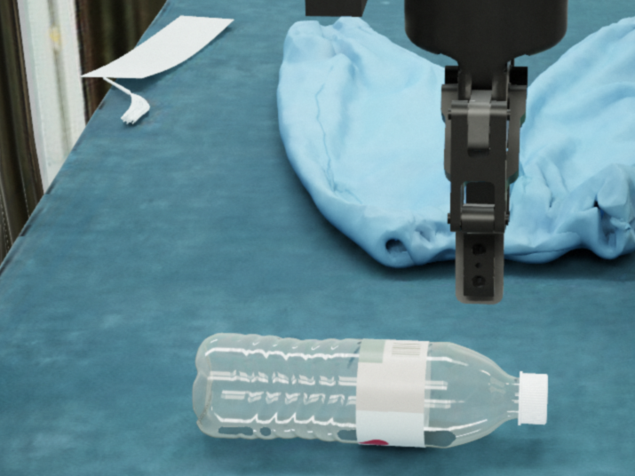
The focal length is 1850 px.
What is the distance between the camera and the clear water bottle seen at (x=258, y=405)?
around 1.1 m
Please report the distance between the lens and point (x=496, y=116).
around 0.8 m
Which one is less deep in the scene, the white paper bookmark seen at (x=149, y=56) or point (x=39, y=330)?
point (x=39, y=330)
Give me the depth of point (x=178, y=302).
around 1.3 m
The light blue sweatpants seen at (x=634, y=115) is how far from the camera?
around 1.6 m
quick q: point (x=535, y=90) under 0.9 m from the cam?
no
